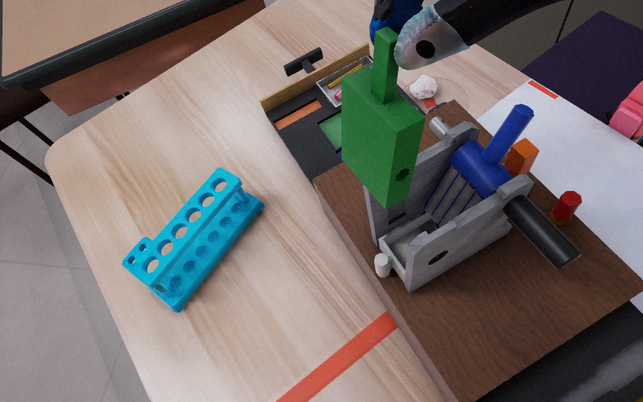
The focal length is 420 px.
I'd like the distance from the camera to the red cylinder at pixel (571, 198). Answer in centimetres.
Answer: 34.7cm.
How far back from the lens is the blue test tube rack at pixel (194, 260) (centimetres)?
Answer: 49.5cm.
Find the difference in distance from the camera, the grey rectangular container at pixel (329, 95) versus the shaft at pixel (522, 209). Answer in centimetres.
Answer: 30.0cm.
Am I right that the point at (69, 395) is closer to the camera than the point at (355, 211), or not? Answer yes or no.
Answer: No.
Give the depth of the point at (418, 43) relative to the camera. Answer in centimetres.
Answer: 17.9cm.
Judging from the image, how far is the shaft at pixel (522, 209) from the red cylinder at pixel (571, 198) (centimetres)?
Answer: 9.3cm.
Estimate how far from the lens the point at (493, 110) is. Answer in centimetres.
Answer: 53.8cm.
